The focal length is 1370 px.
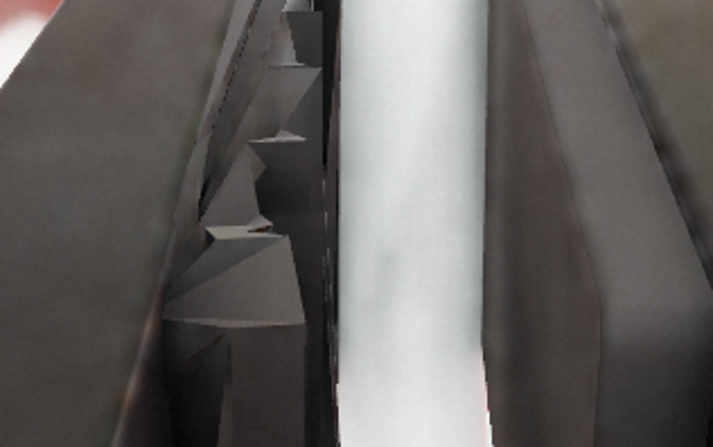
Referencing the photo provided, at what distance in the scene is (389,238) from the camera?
7.7 centimetres

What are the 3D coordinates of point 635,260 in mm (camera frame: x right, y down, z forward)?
(8, 1, 38)

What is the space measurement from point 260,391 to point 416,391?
0.04 m

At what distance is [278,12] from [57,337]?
0.03 metres

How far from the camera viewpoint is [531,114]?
53mm

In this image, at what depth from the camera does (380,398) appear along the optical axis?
81 millimetres

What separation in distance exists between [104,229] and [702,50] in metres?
0.02

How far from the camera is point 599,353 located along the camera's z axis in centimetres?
3.7

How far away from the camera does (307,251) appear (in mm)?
43

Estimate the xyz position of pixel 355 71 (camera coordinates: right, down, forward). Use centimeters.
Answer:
(0.0, -0.8, 7.5)

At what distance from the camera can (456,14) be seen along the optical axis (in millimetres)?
74

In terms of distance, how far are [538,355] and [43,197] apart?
0.067 feet

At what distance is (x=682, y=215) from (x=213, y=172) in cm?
1.5

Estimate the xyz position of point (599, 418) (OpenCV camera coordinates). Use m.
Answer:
(0.007, 0.005, 0.037)

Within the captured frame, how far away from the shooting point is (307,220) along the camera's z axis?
42mm

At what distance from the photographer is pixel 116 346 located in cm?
3.3

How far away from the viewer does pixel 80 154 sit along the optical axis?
4.2 cm
